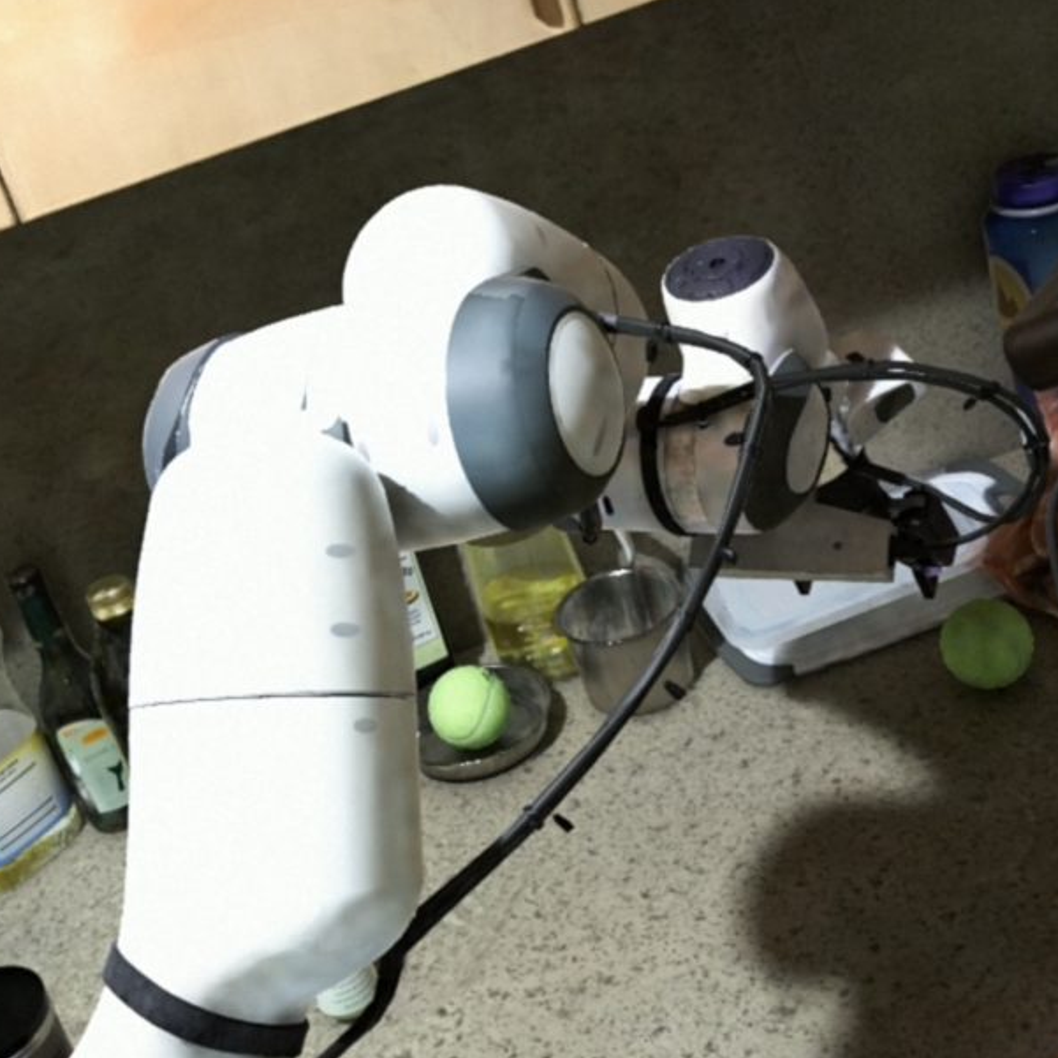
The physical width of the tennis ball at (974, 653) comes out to 7 cm.
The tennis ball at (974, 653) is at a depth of 138 cm.
